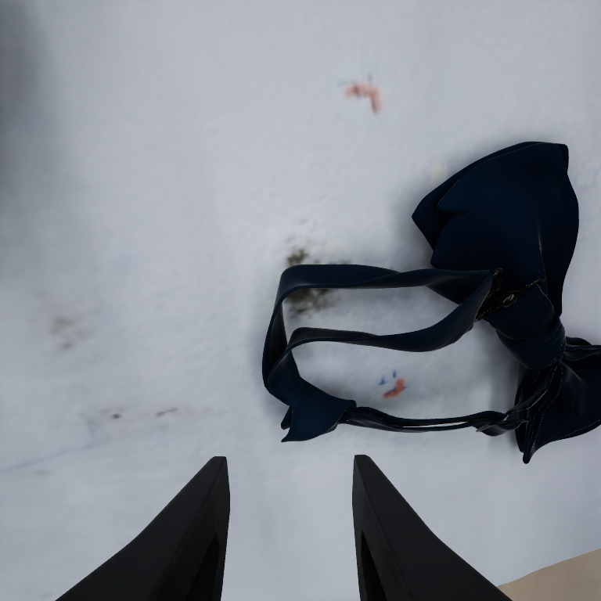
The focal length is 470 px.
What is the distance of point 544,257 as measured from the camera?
142 millimetres

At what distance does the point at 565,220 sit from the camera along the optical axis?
0.138m

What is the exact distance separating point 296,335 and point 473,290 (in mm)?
53

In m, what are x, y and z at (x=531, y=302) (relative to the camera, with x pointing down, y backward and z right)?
(0.001, -0.139, 0.068)

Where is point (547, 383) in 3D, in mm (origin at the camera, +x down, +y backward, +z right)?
(26, -149, 77)

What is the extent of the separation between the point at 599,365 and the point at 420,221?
97 millimetres

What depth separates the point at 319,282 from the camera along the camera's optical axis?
0.134 metres

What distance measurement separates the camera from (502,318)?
0.140 metres

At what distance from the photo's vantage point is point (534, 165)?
0.441 ft

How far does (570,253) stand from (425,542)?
4.21 inches

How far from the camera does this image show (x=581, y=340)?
0.538 ft

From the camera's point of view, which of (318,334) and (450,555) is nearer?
(450,555)

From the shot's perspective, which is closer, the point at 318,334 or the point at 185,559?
the point at 185,559

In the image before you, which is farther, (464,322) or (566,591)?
(566,591)

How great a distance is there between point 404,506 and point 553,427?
0.126m

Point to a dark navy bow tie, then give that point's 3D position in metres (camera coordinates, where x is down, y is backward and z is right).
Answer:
(501, 250), at (-0.014, -0.136, 0.057)

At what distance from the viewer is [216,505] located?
0.089 m

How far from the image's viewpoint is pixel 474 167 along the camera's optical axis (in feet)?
0.425
